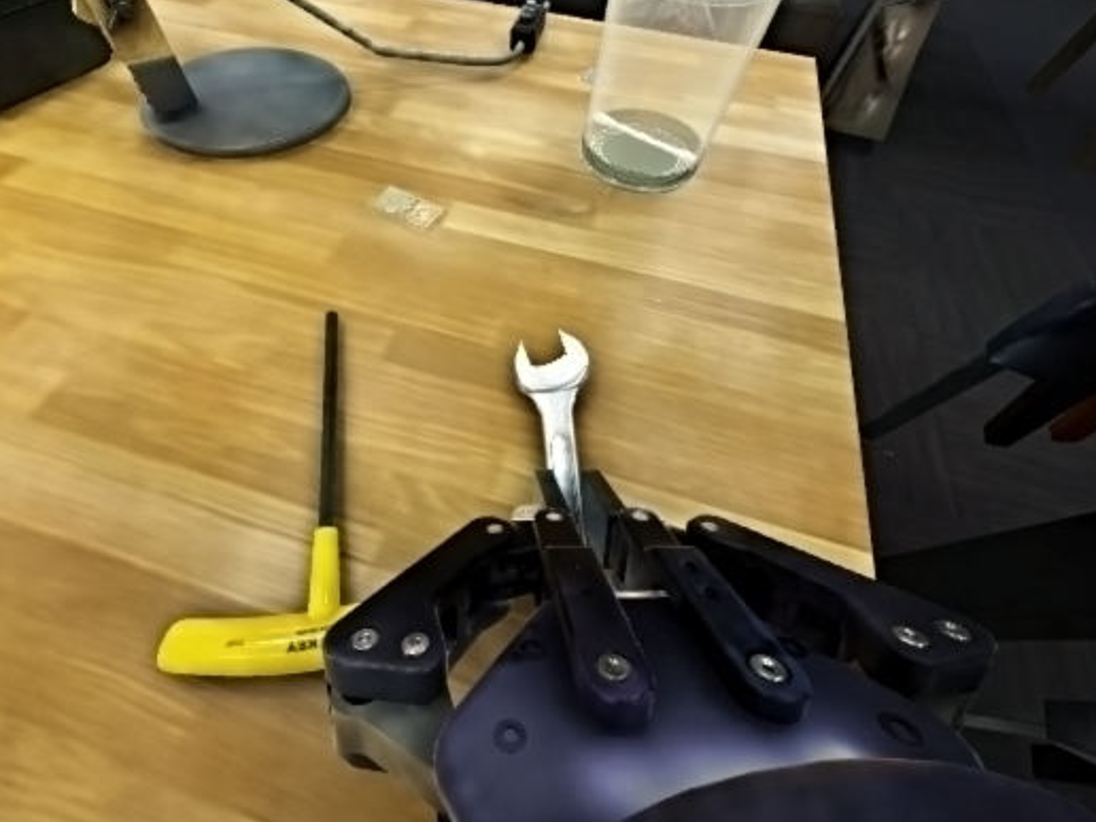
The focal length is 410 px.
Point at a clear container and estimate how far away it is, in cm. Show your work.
Pixel: (642, 105)
Endpoints: (595, 72), (732, 98)
Apparent size = √((732 - 595)² + (98 - 72)²) = 139 px
True size ≈ 8.0 cm
Depth = focal length × true size / apparent size = 410 × 8.0 / 139 = 23.6 cm
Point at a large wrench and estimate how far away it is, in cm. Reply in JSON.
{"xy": [557, 419], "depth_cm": 18.2}
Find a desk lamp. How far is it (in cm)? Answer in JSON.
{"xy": [287, 96], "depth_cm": 30.5}
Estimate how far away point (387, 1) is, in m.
0.412
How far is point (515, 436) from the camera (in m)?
0.191
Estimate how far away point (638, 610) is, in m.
0.089
